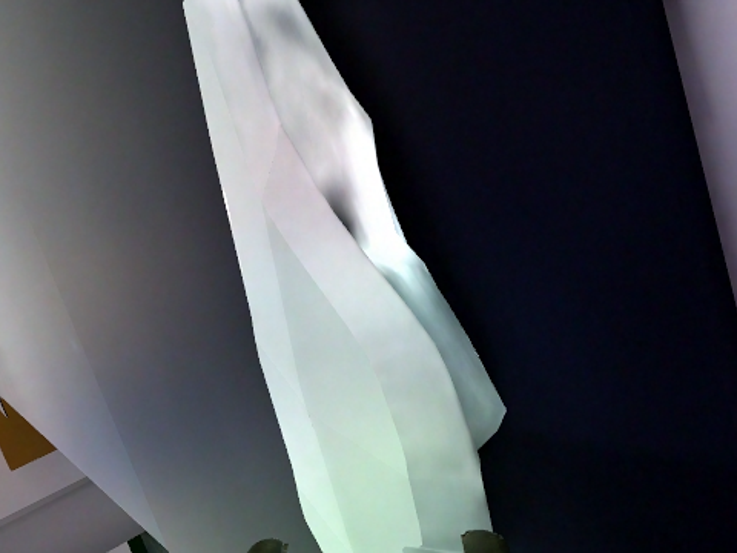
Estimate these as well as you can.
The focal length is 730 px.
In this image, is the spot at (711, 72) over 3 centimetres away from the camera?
yes

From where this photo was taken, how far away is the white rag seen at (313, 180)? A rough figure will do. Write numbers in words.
ten centimetres

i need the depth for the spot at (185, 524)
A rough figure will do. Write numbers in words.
thirty-four centimetres

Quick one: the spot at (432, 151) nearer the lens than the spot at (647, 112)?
no

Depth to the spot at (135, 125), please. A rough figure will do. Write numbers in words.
nineteen centimetres

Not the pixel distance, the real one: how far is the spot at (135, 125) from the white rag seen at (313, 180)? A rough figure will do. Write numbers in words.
ten centimetres

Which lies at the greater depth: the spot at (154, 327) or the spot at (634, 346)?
the spot at (154, 327)

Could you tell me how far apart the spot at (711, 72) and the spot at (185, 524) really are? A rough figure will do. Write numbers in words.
thirty-three centimetres

